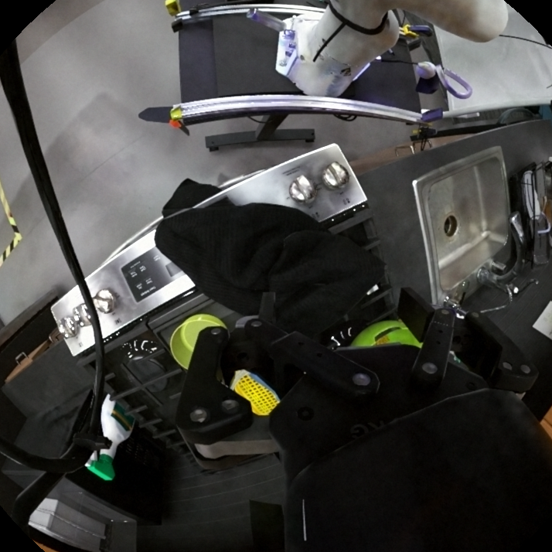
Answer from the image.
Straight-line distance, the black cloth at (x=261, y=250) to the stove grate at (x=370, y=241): 22 cm.
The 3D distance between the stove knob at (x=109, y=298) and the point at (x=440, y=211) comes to 102 cm.
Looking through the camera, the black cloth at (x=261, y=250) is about 40 cm away.
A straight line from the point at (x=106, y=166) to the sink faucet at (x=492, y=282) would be 188 cm long.
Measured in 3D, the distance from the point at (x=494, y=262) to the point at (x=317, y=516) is 108 cm.
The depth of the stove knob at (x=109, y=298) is 42 cm.
